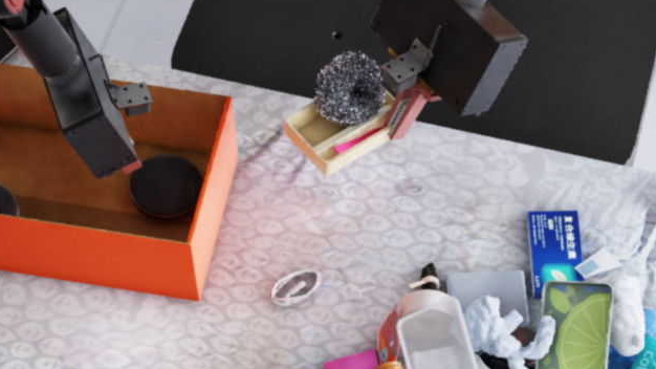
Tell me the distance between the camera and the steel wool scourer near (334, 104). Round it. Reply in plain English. The distance between the lens and the steel wool scourer near (334, 104) is 1.8m.
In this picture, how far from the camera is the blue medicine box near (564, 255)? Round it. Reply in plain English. The z-distance from the camera to the blue medicine box near (564, 255) is 1.9m.
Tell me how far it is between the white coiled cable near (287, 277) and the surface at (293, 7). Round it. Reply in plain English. The estimated distance from the surface at (293, 7) to the white coiled cable near (287, 277) is 0.5m.
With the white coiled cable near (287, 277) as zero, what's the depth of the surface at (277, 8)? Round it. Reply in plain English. The surface at (277, 8) is farther from the camera than the white coiled cable near (287, 277) by 0.4m.
